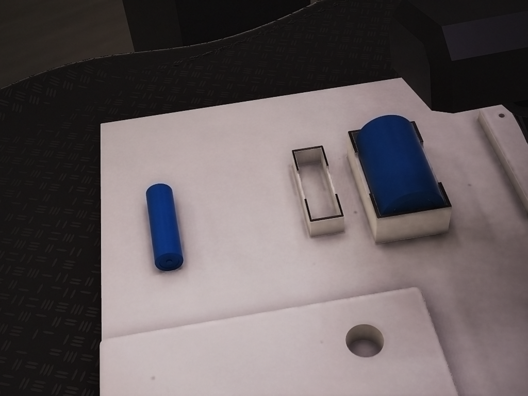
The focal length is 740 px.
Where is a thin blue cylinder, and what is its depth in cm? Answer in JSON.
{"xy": [161, 244], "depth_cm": 37.6}
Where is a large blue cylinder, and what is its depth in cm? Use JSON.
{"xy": [391, 186], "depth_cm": 37.1}
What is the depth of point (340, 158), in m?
0.428
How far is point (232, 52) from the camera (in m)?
0.513
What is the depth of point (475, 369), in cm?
33.3
